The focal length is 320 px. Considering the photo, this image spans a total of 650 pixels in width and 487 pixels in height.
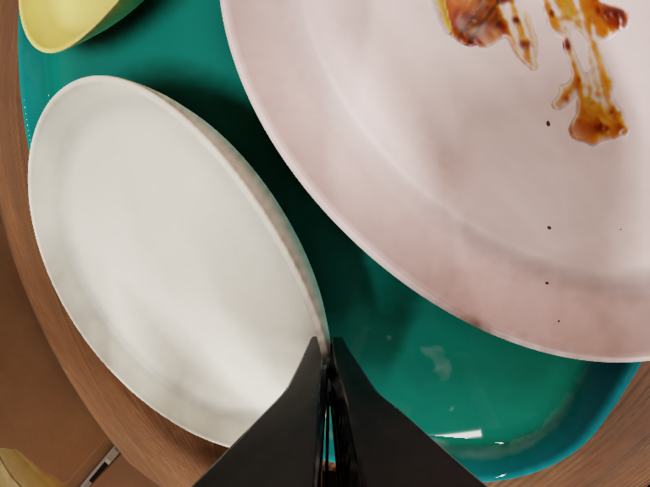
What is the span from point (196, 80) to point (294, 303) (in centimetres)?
8.4

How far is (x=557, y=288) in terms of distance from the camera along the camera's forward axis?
65mm

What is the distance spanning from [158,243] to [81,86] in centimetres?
6.7

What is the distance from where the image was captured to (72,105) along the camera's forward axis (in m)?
0.088

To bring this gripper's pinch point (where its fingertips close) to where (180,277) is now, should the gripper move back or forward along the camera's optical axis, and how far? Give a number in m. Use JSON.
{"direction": "forward", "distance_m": 0.020}

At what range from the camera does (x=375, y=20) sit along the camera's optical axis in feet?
0.213

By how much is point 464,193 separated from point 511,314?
0.032 m

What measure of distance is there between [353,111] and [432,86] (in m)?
0.022

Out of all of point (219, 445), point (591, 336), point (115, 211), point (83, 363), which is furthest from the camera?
point (83, 363)

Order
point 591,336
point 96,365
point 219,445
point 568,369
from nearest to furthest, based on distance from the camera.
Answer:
point 591,336 < point 568,369 < point 219,445 < point 96,365

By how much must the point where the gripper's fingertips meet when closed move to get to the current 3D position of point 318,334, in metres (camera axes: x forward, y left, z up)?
(-0.021, 0.002, 0.012)

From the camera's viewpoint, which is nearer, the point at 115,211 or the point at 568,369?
the point at 568,369

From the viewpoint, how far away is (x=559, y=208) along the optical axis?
6.1 cm

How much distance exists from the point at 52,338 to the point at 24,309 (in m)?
0.066

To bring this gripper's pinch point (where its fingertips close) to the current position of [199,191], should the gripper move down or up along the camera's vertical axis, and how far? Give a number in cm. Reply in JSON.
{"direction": "up", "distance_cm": 5.2}

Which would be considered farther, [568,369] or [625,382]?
[568,369]

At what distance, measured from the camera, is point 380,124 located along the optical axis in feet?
0.251

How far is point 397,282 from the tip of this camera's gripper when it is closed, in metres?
0.032

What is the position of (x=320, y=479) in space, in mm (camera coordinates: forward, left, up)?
(69, 1, -64)

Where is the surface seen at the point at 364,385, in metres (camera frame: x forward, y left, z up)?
(0.061, -0.008, -0.030)

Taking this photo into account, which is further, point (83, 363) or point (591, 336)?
point (83, 363)

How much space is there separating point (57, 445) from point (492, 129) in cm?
88.3

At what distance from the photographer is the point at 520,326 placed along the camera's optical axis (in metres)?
0.062

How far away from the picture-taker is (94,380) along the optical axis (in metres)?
0.319

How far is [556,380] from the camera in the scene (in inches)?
3.63

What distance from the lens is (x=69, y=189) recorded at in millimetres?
127

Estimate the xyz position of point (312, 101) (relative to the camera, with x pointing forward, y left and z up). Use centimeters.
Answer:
(7.7, 0.3, 3.7)
